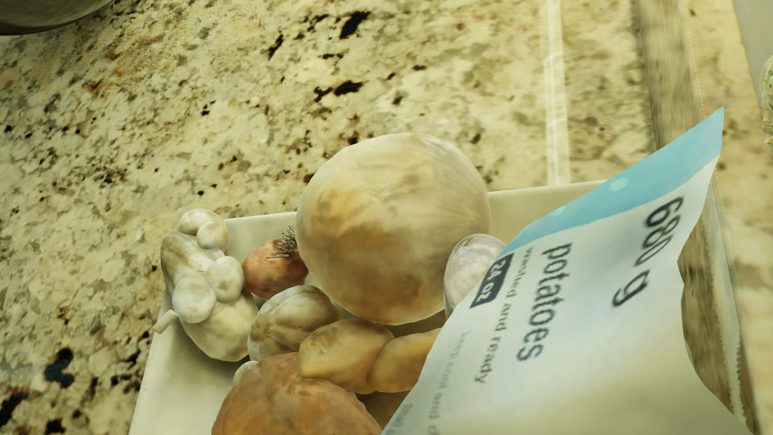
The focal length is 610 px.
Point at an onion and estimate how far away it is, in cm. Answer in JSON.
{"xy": [364, 242], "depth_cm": 25.7}
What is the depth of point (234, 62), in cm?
48.9
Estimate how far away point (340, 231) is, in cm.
26.1
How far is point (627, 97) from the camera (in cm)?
37.1
